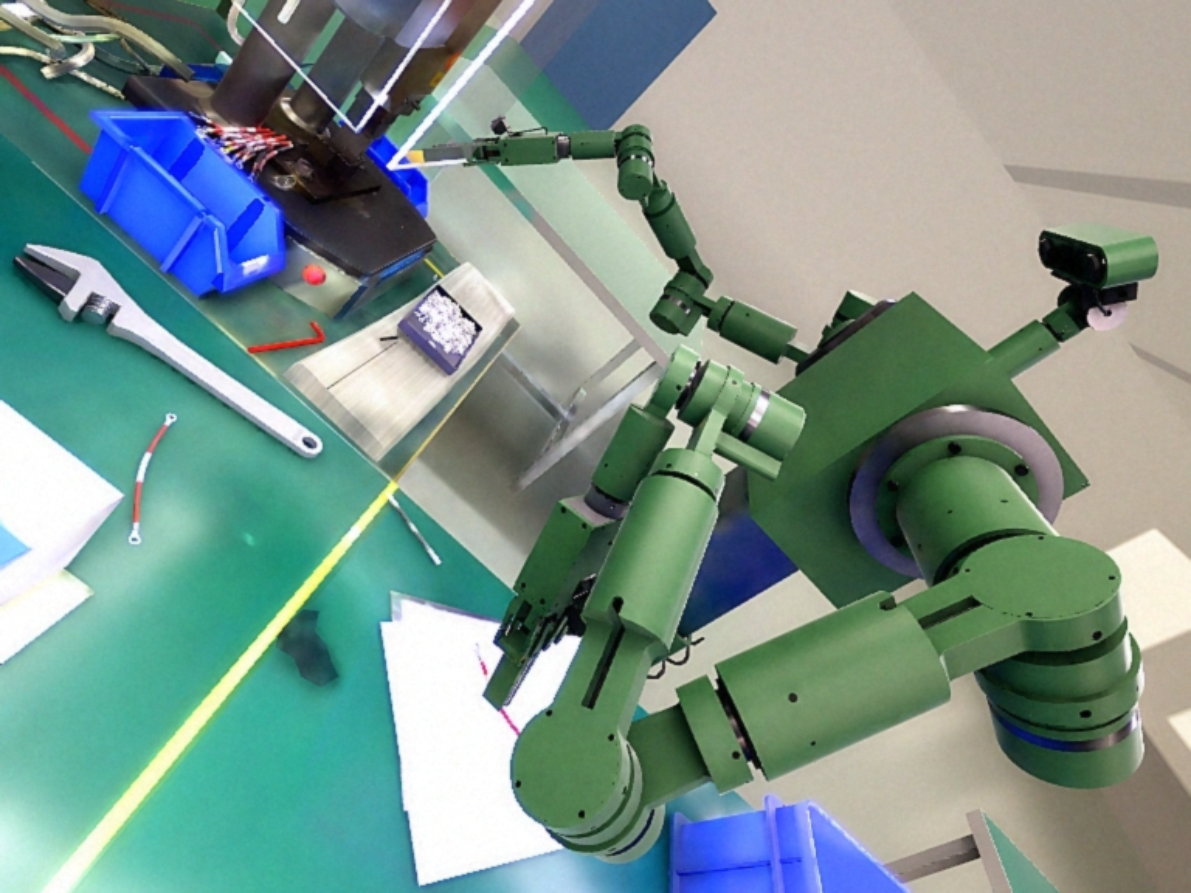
Calculate the distance from the blue bin located at (213, 217) to the transparent guard panel located at (464, 120). I need it in centimetres. Just the number.
=> 29.7
How wide is the blue bin located at (213, 217), so I know how far to open the claw, in centimetres? Just the number.
=> 13.9
how far between the silver adjustable wrench located at (152, 335) and the black plate located at (326, 174)
I need it in centimetres. Just the number.
=> 38.3
In terms of distance to the camera, which is greater: the black plate located at (326, 174) or the blue bin located at (213, 217)?
=> black plate
I want the one farther from the camera, the silver adjustable wrench or the transparent guard panel located at (464, 120).
=> transparent guard panel
